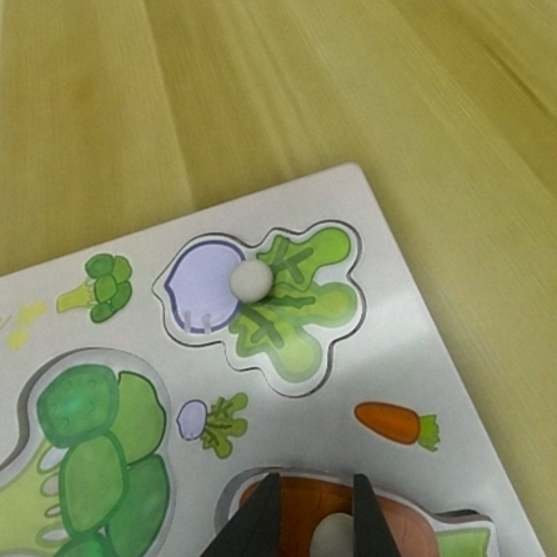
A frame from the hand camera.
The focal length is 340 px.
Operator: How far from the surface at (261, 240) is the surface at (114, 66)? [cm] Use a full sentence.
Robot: Between the surface at (114, 66) and the surface at (261, 240), the distance is 14.6 cm.
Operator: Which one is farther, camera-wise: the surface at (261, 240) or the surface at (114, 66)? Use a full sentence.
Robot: Of the surface at (261, 240) and the surface at (114, 66), the one sitting further away is the surface at (114, 66).
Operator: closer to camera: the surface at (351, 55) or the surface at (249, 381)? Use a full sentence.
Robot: Of the surface at (351, 55) and the surface at (249, 381), the lower depth value goes to the surface at (249, 381).
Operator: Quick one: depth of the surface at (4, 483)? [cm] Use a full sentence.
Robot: The camera sees the surface at (4, 483) at a depth of 12.7 cm.
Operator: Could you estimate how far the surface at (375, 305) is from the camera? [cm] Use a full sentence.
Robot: The distance between the lens and the surface at (375, 305) is 11.2 cm.
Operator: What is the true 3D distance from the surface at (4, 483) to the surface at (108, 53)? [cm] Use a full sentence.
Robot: As the crow flies, the surface at (4, 483) to the surface at (108, 53) is 19.5 cm.
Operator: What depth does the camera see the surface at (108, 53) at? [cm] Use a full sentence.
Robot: Looking through the camera, the surface at (108, 53) is about 19.2 cm away.
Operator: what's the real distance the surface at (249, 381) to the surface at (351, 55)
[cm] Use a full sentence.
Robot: The straight-line distance between the surface at (249, 381) and the surface at (351, 55) is 16.5 cm.
